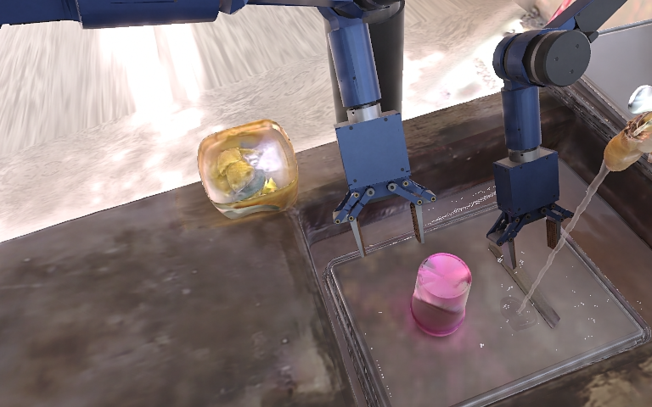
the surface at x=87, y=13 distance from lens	297 mm
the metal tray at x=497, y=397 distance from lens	636 mm
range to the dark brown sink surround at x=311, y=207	785 mm
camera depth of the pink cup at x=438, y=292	599 mm
